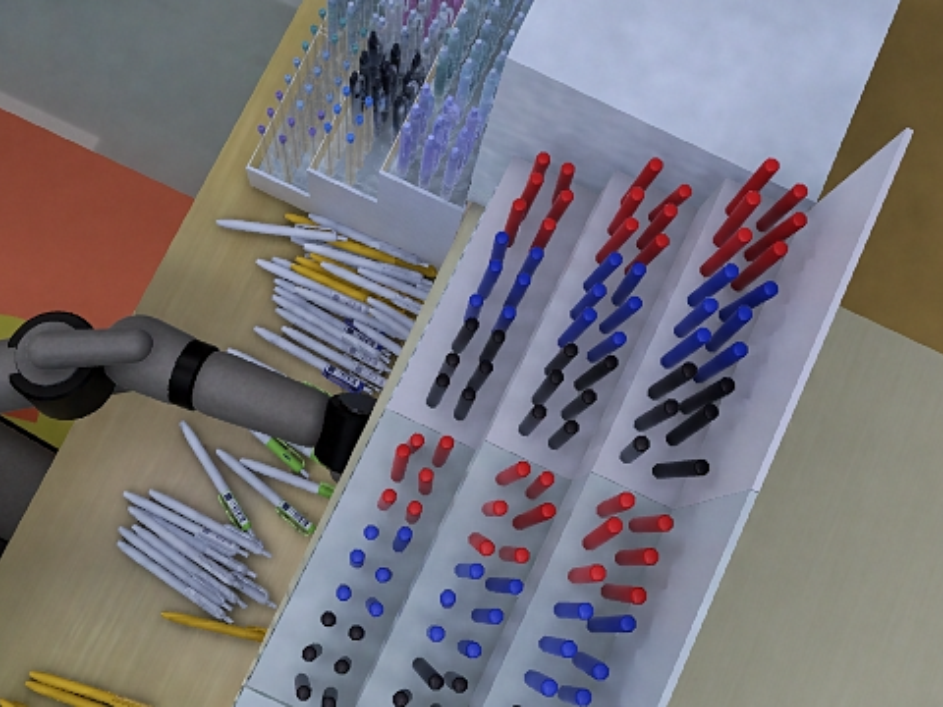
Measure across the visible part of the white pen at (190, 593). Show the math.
Physical span ≈ 14.4 cm
Endpoints: (118, 542), (231, 622)
Span in pixels = √((231 - 118)² + (622 - 542)²) = 138 px
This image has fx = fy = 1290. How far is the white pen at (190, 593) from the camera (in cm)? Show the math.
Depth = focal length × physical span / span in pixels = 1290 × 14.4 / 138 = 134.6 cm
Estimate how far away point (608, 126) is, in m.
0.85
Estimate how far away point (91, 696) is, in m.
1.30
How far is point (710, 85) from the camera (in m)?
0.83
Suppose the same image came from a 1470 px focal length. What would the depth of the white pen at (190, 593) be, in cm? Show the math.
Depth = focal length × physical span / span in pixels = 1470 × 14.4 / 138 = 153.4 cm
